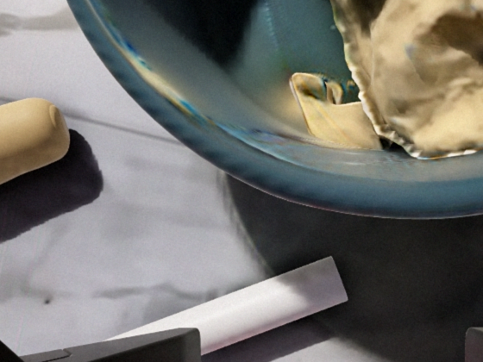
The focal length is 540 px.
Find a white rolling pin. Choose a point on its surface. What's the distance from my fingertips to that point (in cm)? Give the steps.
Where the fingertips would meet: at (332, 356), depth ≈ 11.0 cm
White rolling pin: at (223, 315), depth ≈ 21.9 cm
Ahead = object depth − fingertip depth = 21.9 − 11.0 = 10.9 cm
Right of the fingertips ≈ -3.9 cm
Down from the fingertips ≈ 1.0 cm
Distance = √(ahead² + right² + down²) = √(10.9² + (-3.9)² + 1.0²) = 11.6 cm
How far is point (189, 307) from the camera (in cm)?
24.0
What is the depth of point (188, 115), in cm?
15.7
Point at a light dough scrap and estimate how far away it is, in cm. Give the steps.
Position in the image: (355, 130)
Edges: (292, 93), (388, 149)
Span in the image = √((388 − 292)² + (149 − 93)²) = 111 px
Real span ≈ 4.8 cm
Distance from the camera = focal length × real span / span in the image = 540 × 4.8 / 111 = 23.4 cm
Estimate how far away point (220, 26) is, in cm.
24.1
